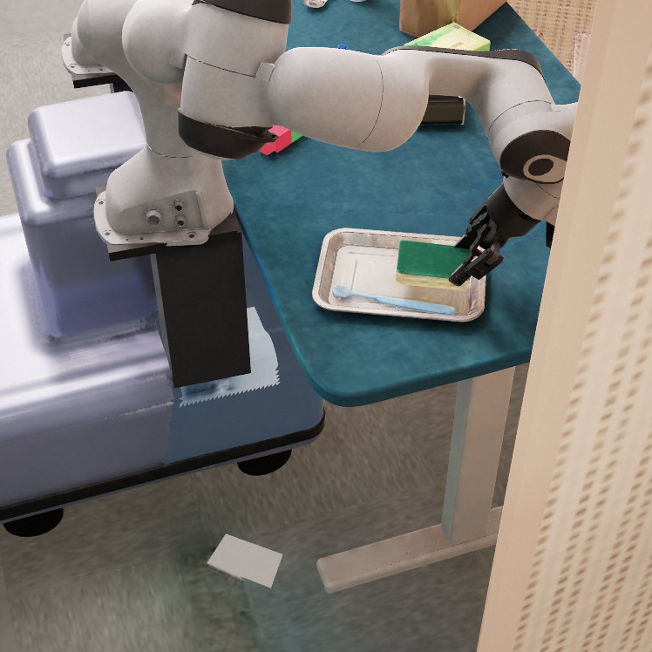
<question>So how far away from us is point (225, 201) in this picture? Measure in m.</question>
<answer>1.81</answer>
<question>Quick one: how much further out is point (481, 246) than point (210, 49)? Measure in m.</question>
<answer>0.34</answer>
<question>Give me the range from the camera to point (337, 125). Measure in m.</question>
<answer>1.28</answer>
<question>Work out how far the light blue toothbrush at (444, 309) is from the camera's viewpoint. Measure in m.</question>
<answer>1.68</answer>
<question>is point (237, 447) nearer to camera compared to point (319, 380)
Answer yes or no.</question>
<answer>no</answer>
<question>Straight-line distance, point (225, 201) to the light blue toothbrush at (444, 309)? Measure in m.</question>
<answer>0.40</answer>
